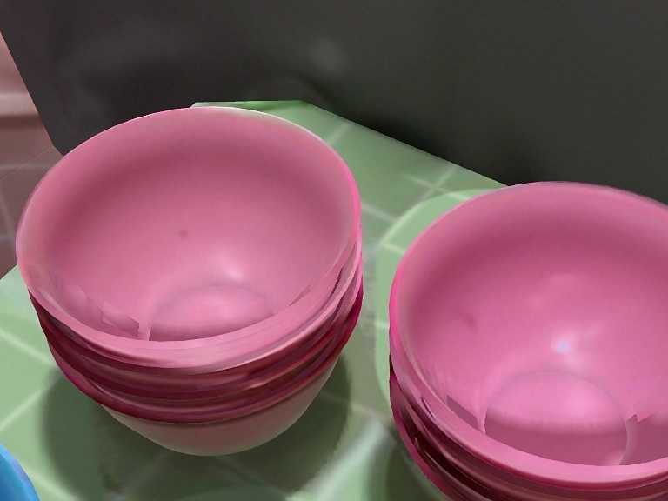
1. Report the depth value at the point at column 354, row 253. Use cm.
Approximately 23.5 centimetres.
2. how far between the point at column 170, row 399 and the point at column 271, row 276
Use cm.
Approximately 5.8 centimetres.
3. Estimate the real-world distance between the point at column 102, row 283 and the point at column 133, row 258. Use cm.
Approximately 1.2 centimetres.
4. Camera distance of the point at column 102, row 283 (cm)?
Approximately 25.9 centimetres.
5. For this image, determine the depth of the point at column 200, row 260. Use cm.
Approximately 27.5 centimetres.
6. Tell me how far it is between the point at column 200, row 260 and the point at column 354, row 253. Use cm.
Approximately 5.6 centimetres.
